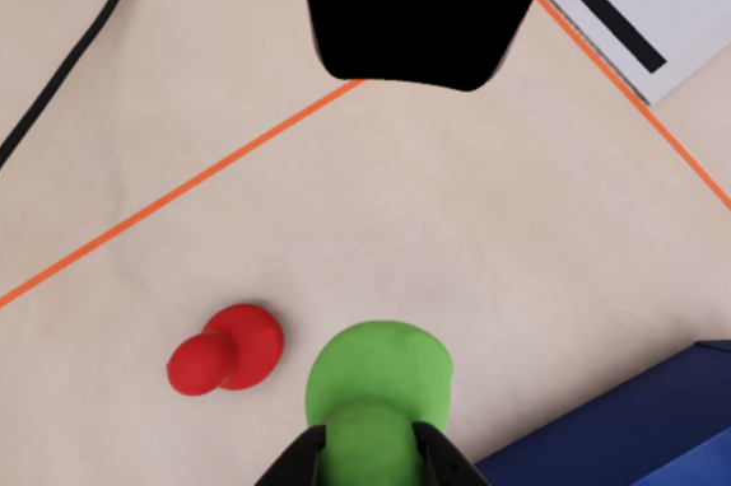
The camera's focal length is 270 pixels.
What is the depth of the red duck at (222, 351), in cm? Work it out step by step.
Physical span ≈ 4.1 cm
Endpoints: (202, 328), (253, 386)
Span in pixels = √((253 − 202)² + (386 − 328)²) = 77 px
Depth = focal length × physical span ÷ span in pixels = 270 × 4.1 ÷ 77 = 14.4 cm
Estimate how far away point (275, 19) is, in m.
0.185
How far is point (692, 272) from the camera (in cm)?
16.9
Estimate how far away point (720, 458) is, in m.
0.153
